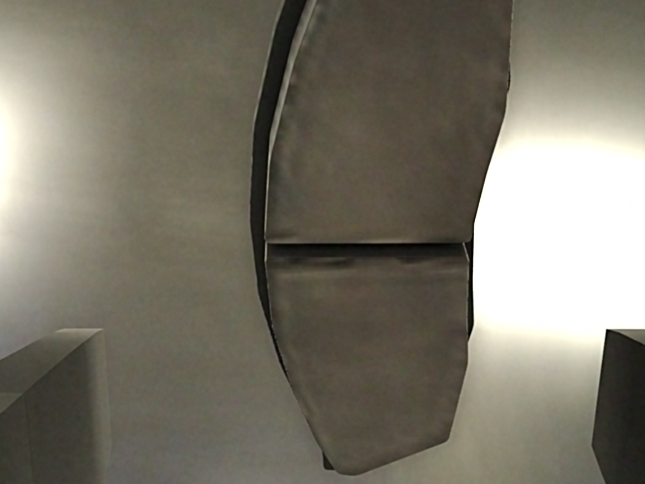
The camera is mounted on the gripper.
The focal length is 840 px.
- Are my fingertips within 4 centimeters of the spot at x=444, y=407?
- yes
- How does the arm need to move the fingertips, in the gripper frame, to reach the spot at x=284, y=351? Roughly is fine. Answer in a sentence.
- Shift 1 centimeter left, 0 centimeters up and 1 centimeter forward.
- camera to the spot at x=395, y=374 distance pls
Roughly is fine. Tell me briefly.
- About 14 centimeters from the camera.
